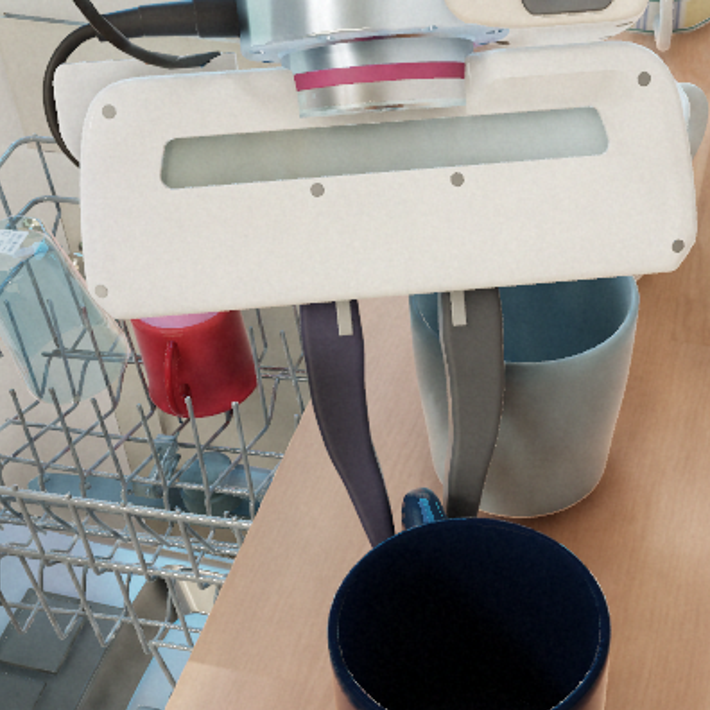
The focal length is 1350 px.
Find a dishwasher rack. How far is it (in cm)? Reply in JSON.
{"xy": [230, 493], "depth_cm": 97.2}
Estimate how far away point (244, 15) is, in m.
0.416
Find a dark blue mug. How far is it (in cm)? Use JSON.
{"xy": [476, 703], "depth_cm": 48.5}
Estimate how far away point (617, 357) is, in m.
0.504
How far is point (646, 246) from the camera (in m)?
0.444
